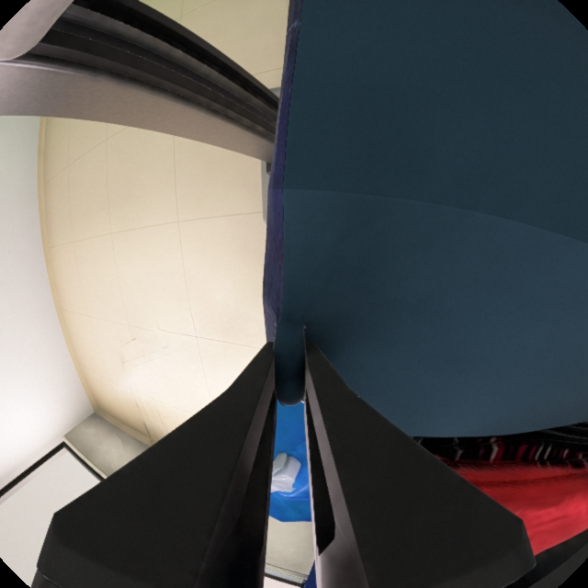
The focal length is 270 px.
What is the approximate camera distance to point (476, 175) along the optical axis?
0.05m

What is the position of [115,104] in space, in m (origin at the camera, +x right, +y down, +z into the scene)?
(-0.181, -0.192, 0.186)

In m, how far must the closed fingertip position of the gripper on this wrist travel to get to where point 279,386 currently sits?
0.02

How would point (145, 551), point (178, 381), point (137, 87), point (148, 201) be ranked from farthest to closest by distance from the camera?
point (178, 381), point (148, 201), point (137, 87), point (145, 551)

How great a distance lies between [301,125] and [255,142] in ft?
1.46

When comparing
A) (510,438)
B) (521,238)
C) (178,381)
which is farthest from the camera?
(178,381)

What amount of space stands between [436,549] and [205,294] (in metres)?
1.28

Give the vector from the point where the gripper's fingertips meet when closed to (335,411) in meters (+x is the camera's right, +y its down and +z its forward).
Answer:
(0.008, 0.000, -0.044)

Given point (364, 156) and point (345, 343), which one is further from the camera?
point (345, 343)

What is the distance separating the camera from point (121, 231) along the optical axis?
4.327 ft

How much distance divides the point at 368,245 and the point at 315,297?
0.02 m

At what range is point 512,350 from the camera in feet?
0.23

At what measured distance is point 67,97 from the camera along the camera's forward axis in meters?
0.14

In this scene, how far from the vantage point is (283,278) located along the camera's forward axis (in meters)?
0.08

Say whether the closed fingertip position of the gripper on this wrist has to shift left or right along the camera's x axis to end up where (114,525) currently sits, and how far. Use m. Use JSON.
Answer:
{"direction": "left", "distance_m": 0.018}

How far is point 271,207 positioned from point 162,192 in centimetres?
133.0

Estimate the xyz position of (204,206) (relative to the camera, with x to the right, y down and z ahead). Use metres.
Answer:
(-0.387, -0.379, 1.091)

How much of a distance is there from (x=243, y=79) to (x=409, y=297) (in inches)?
16.03

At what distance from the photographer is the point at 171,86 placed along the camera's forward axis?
7.76 inches

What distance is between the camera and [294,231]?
2.80 inches

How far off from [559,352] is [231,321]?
1220 millimetres

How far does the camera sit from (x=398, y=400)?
0.316 ft

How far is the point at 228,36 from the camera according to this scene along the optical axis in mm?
805

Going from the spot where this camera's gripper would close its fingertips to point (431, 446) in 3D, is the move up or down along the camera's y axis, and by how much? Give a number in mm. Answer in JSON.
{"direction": "down", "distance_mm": 65}

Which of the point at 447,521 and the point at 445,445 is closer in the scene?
the point at 447,521

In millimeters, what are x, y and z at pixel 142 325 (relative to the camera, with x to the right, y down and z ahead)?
(-918, 193, 1473)

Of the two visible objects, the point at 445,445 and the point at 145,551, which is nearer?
the point at 145,551
